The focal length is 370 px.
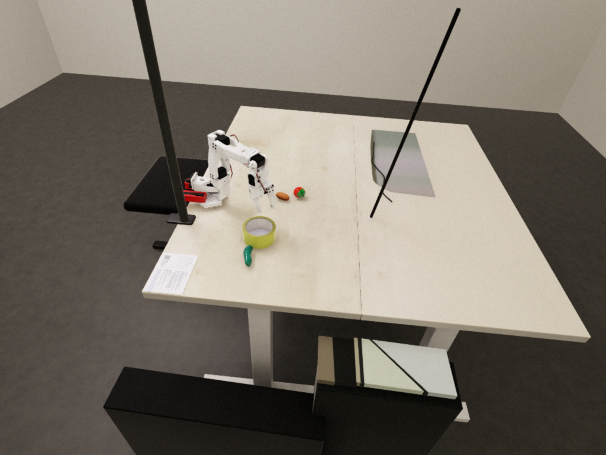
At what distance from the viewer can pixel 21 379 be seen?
4.914 ft

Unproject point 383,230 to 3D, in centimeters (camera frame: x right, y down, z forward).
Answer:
(25.7, 0.9, 117.8)

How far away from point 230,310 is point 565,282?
72.51 inches

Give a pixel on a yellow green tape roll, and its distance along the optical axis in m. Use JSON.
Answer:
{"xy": [264, 228], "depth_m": 1.146}

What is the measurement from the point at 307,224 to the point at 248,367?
77.6cm

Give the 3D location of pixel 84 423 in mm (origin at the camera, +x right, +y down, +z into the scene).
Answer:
(-823, 736, 1386)

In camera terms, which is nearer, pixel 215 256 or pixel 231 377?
pixel 215 256

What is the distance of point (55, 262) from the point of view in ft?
6.495

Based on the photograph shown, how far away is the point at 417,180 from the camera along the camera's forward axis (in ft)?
4.607

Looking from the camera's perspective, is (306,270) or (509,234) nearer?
(306,270)

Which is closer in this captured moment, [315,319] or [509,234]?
[509,234]

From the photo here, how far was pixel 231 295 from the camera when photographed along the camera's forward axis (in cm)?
95.1

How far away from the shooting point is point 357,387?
2.874 feet

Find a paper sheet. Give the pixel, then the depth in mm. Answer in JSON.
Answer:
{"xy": [161, 281], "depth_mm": 972}

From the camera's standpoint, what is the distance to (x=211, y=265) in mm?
1027

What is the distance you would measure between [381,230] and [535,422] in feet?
3.501

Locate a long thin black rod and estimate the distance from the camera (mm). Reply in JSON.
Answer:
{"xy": [434, 66], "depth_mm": 870}

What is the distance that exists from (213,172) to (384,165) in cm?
70.4

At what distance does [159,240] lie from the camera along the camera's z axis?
2151 mm

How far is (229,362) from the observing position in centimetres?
159.9
